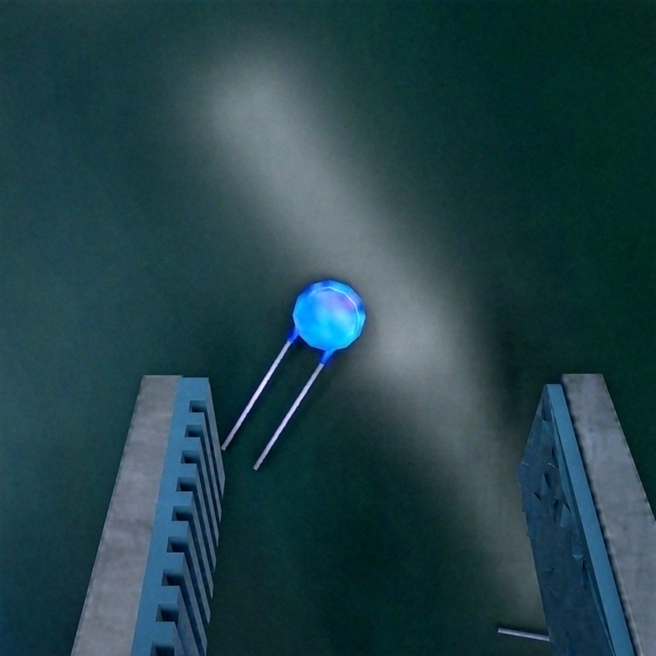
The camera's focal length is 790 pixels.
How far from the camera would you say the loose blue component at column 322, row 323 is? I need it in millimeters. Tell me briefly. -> Approximately 141 mm.
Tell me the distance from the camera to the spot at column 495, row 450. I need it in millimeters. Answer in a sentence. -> It's about 150 mm away.
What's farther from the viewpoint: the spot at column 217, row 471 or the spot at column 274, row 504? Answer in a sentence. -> The farther one is the spot at column 274, row 504.
